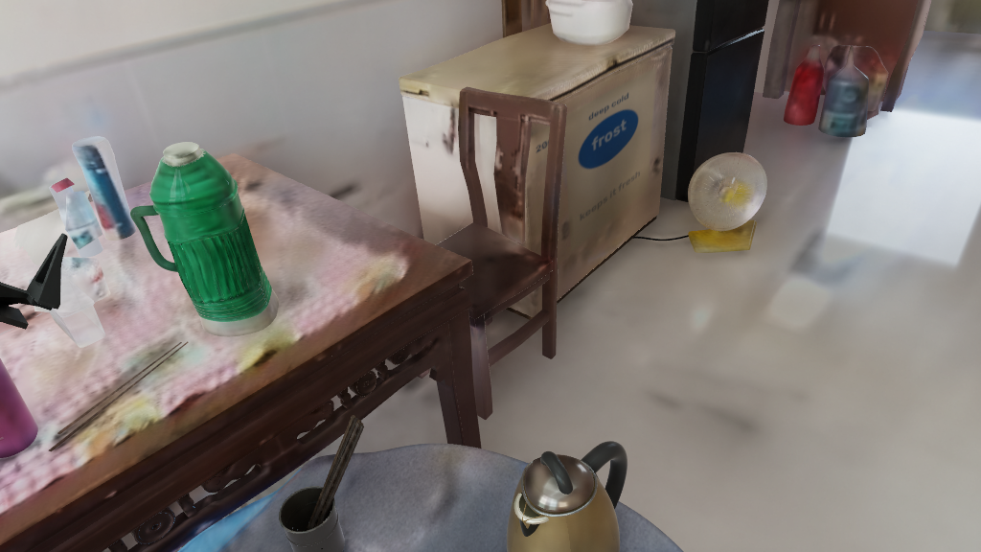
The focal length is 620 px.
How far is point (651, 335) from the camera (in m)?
2.317
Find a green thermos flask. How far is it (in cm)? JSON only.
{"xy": [191, 208], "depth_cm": 99.2}
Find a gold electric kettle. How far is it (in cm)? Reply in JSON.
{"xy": [545, 521], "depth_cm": 80.4}
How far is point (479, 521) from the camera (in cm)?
101.9
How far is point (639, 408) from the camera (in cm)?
201.2
